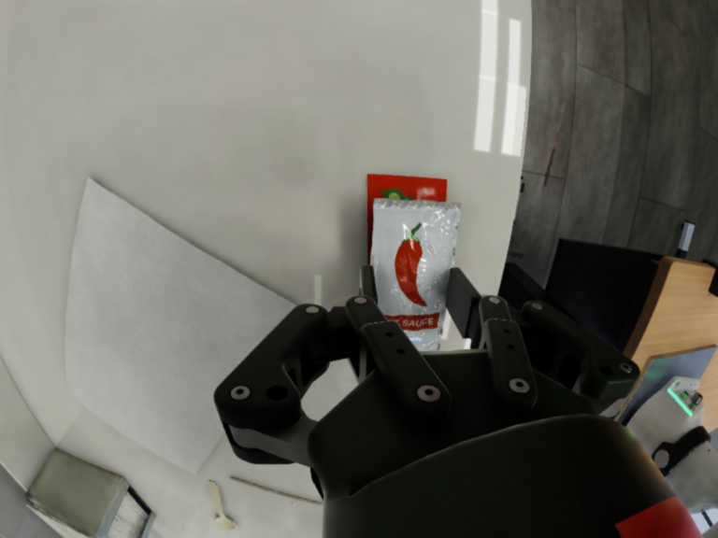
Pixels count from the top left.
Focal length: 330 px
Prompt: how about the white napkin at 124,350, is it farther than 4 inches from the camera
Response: yes

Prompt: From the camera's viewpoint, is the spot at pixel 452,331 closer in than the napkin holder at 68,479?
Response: yes

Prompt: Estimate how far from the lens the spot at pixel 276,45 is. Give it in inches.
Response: ~5.8 inches

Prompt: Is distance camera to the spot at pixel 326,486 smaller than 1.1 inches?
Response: no

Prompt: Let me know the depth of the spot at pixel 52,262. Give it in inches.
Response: ~7.6 inches

